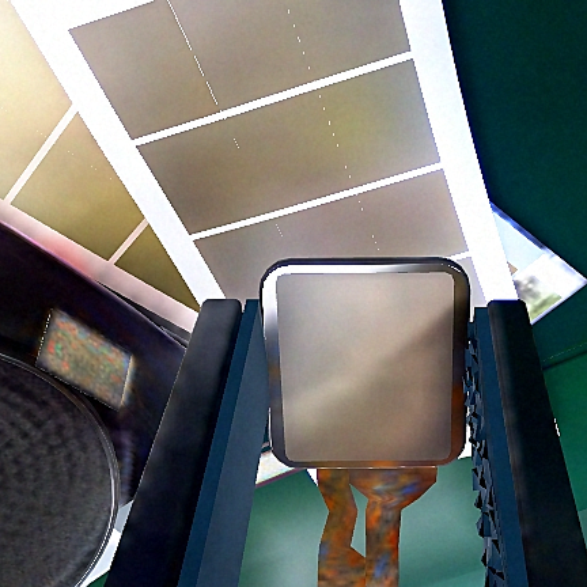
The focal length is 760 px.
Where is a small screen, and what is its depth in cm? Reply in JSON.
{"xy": [382, 427], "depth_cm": 13.1}
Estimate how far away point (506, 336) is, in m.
0.113
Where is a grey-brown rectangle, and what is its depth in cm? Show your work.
Location: (140, 97)
Edges: (116, 12), (171, 127)
Apparent size = √((171 − 116)² + (127 − 12)²) = 127 px
True size ≈ 3.3 cm
Distance from the camera = focal length × true size ÷ apparent size = 760 × 3.3 ÷ 127 = 19.7 cm
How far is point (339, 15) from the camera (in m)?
0.198
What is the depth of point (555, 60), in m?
0.215
